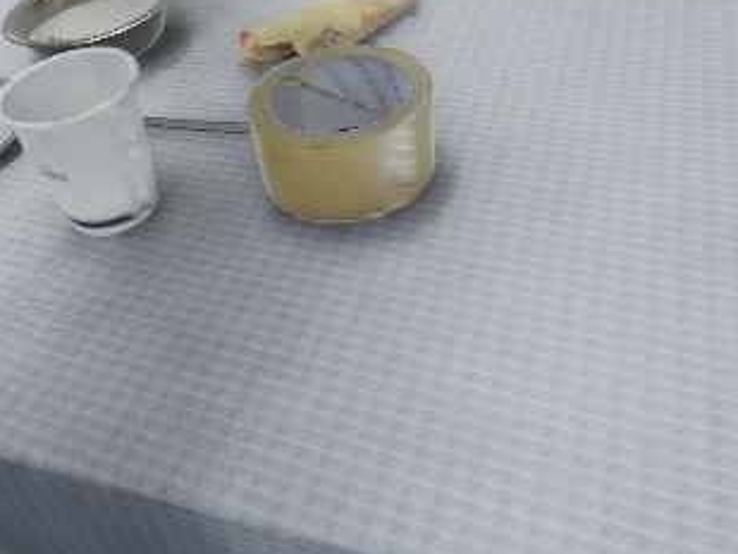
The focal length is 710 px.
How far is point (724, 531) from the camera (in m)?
0.235
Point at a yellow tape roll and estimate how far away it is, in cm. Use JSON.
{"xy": [373, 173], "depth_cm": 35.6}
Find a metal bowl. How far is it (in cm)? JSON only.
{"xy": [37, 8], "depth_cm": 58.1}
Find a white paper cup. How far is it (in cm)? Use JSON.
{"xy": [94, 177], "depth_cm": 37.1}
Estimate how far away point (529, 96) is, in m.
0.434
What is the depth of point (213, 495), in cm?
27.4
